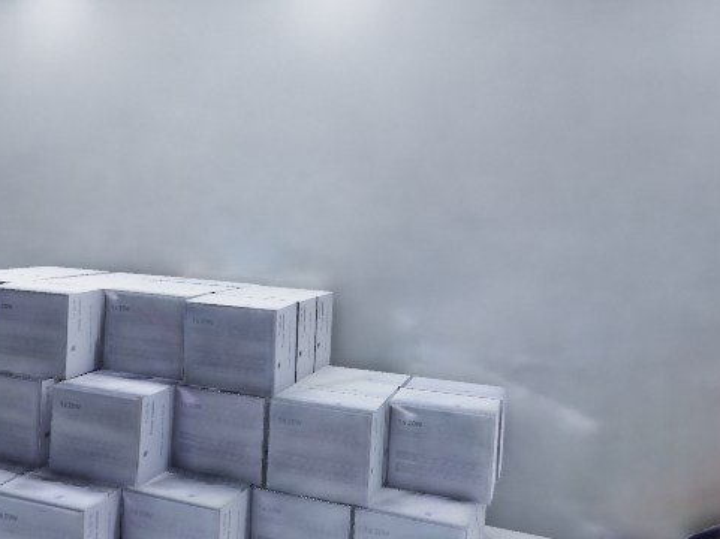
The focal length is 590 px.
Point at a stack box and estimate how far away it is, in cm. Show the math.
Location: (21, 342)
Opposite edges: (41, 373), (45, 283)
Span in the image = sqrt((45 - 41)^2 + (373 - 283)^2) = 90 px
Actual span: about 9.1 cm
Distance = focal length * actual span / span in the image = 590 * 9.1 / 90 = 59.7 cm
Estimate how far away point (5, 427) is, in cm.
56.7
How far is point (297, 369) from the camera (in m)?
0.587
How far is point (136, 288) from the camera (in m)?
0.619
